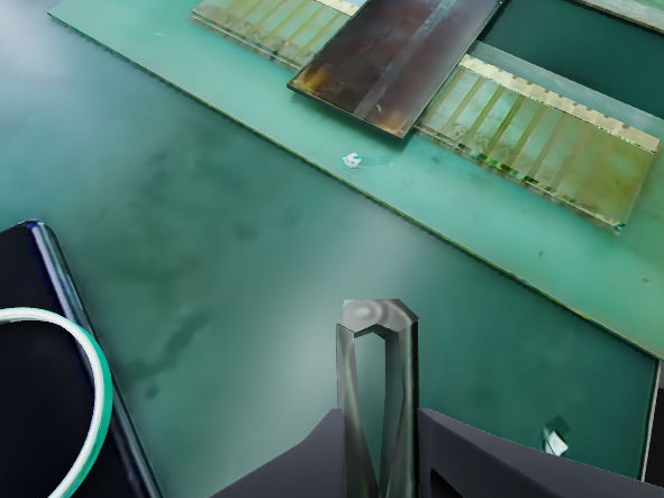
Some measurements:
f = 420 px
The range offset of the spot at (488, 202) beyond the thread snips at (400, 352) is 10.2 centimeters.
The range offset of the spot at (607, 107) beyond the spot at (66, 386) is 7.4 centimeters.
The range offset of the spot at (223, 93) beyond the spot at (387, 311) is 12.8 centimeters.
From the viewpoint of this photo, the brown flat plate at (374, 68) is 23.1 centimeters away.
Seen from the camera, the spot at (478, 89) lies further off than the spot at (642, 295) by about 4.6 centimeters.
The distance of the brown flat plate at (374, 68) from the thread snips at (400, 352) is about 17.9 centimeters.
